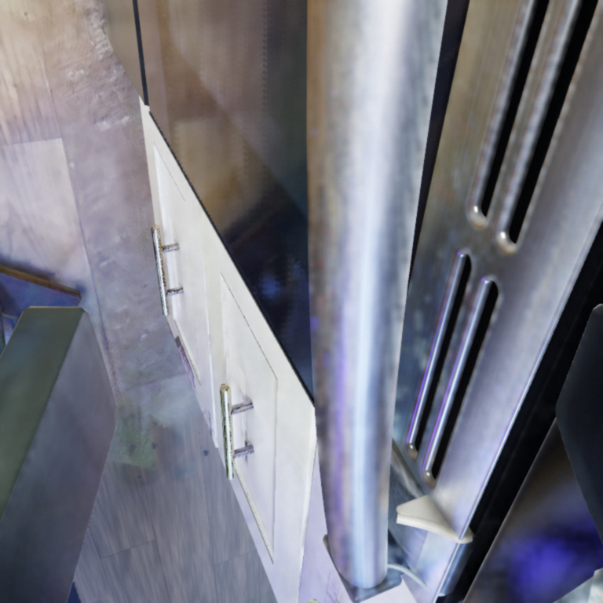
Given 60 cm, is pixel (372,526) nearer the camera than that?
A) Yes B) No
A)

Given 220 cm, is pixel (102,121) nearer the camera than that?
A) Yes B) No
A)

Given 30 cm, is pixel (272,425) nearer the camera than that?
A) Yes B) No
B)

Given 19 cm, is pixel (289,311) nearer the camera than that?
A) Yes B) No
B)

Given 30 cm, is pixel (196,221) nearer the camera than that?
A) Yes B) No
B)

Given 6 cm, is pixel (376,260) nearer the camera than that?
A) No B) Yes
A)

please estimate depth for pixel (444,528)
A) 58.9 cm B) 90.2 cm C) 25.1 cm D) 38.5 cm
C)

